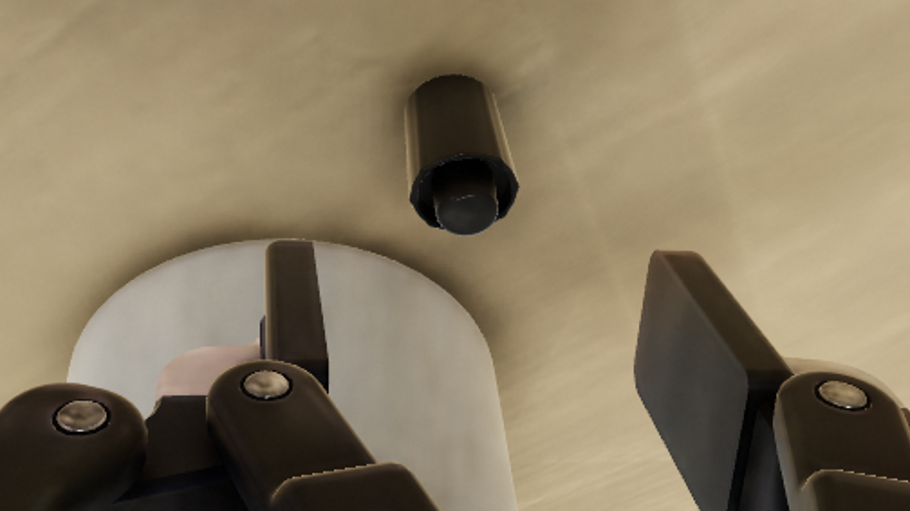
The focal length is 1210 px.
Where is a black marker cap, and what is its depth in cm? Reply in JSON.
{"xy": [450, 132], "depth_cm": 19.9}
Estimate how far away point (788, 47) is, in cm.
20.9
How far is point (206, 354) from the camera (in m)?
0.139
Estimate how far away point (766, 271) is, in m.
0.244
